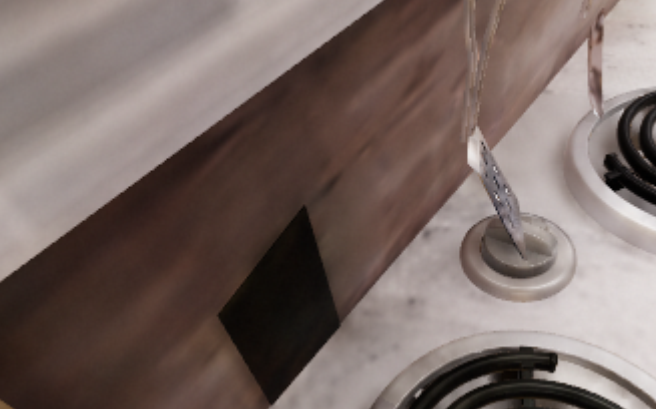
[INFO] the shiny perforated disc @ <594, 43> distance from viewpoint: 20.9 centimeters
[INFO] the point at <394, 279> or the hanging metal spatula @ <498, 183> nearer camera: The hanging metal spatula @ <498, 183>
[INFO] the point at <416, 311> observed depth: 23.6 centimeters
[INFO] camera-to-point at <638, 63> distance: 34.3 centimeters
[INFO] the point at <374, 307> z-depth: 24.2 centimeters
[INFO] estimated depth of the point at <612, 313>: 21.6 centimeters
